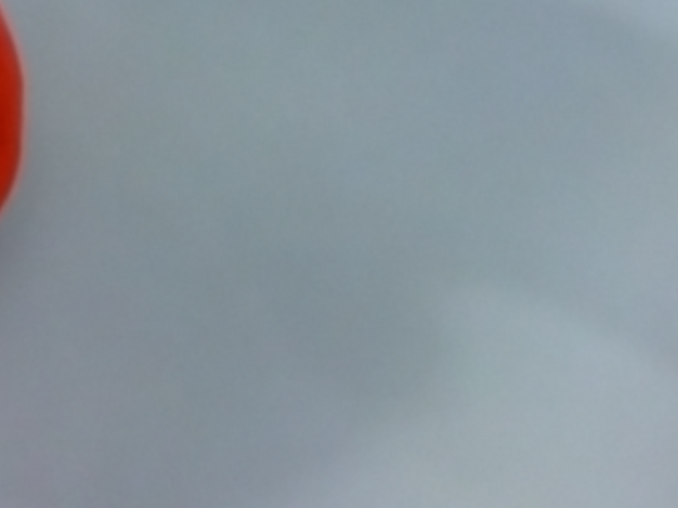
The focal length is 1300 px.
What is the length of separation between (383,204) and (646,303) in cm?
7.2

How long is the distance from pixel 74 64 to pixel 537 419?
0.483 feet

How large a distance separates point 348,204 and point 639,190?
9.0 cm

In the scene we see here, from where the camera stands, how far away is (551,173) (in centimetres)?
36.9

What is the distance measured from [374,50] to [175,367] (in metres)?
0.131

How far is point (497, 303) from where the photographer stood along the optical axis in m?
0.332

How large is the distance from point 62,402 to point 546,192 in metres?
0.153

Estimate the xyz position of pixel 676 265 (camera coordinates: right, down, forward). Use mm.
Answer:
(89, 2, 361)

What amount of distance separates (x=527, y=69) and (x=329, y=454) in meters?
0.156

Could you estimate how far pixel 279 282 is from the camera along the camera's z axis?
0.314 m

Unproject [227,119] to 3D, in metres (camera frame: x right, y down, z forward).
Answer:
(-0.029, -0.036, 0.343)

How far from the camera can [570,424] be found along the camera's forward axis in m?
0.316

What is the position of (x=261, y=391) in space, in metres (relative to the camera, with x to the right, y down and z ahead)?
(-0.018, 0.030, 0.293)

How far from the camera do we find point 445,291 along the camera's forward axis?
1.079 ft

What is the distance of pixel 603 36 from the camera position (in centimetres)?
41.7

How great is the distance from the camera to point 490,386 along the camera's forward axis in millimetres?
315

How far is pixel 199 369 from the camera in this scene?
0.956 ft

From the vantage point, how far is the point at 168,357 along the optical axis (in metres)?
0.291
